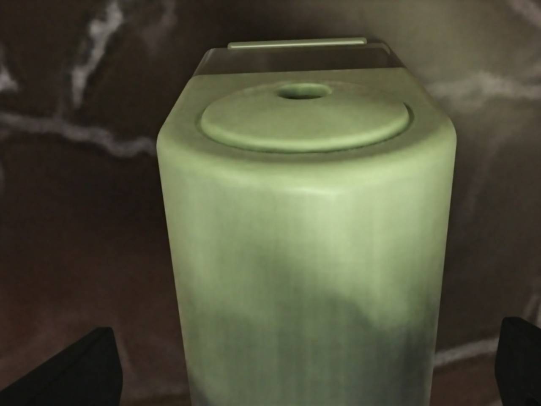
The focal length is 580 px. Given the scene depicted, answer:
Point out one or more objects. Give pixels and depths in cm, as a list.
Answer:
- cream pencil sharpener (316, 162): 7.4 cm

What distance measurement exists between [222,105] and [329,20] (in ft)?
0.21

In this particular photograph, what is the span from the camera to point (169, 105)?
155mm

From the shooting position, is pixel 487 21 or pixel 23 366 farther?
pixel 23 366

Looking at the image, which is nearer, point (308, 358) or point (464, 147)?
point (308, 358)

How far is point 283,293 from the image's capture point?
0.08 metres

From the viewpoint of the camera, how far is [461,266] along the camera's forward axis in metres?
0.17

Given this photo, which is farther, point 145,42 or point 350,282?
point 145,42

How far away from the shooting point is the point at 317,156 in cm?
7.6

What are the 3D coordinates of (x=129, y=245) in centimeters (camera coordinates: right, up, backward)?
(-4.2, -1.3, -17.5)

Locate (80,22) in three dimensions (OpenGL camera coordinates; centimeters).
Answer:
(-4.8, 4.5, -14.6)

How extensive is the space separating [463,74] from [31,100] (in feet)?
0.37

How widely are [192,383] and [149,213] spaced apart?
0.245 ft

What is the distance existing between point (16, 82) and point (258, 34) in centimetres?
6.5

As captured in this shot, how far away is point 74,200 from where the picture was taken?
168mm

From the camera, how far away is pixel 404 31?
0.477 ft

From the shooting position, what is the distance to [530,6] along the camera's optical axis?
0.466 feet

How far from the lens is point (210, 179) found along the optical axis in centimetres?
7.7
